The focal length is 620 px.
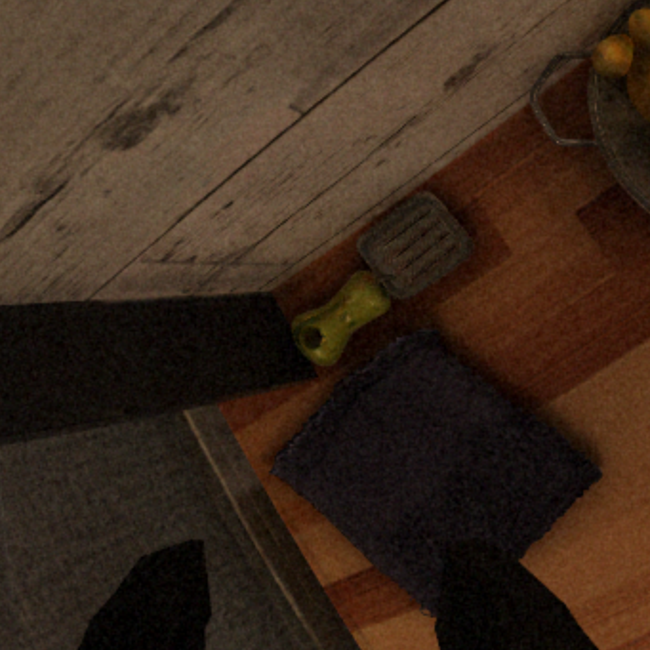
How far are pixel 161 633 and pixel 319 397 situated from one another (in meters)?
0.202

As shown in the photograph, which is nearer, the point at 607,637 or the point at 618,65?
the point at 618,65

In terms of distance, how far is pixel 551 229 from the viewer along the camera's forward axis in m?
0.239

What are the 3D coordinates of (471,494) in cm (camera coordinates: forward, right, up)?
(25.2, 6.2, -7.2)

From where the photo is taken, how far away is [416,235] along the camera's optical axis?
0.248m

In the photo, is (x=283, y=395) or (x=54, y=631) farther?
(x=283, y=395)

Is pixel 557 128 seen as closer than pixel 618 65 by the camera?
No

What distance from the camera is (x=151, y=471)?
30.1cm

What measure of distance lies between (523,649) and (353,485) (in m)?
0.194

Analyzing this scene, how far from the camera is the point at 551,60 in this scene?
200 millimetres

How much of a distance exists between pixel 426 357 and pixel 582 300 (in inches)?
2.66

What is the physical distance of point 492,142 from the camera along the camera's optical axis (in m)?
0.245

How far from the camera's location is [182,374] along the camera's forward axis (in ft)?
0.684

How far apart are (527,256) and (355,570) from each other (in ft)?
0.549

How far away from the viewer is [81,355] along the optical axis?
0.173m

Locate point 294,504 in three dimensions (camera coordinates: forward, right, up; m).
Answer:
(0.298, -0.015, -0.088)

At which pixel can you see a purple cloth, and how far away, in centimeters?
[399, 456], 27.0 centimeters

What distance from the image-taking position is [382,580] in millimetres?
282
